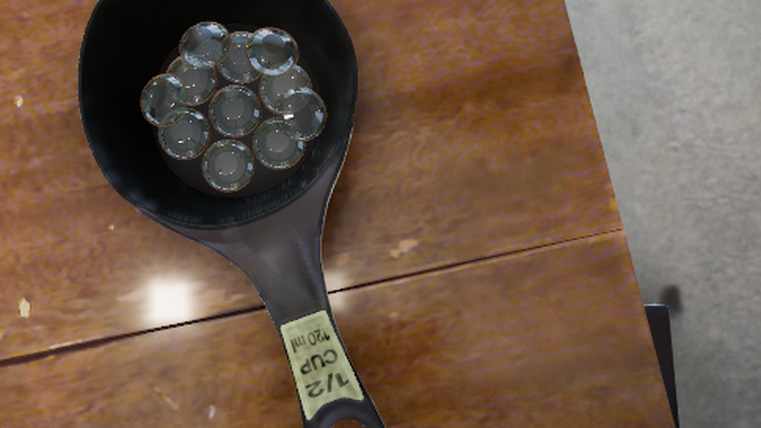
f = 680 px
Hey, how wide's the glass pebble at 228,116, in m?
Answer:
0.018 meters
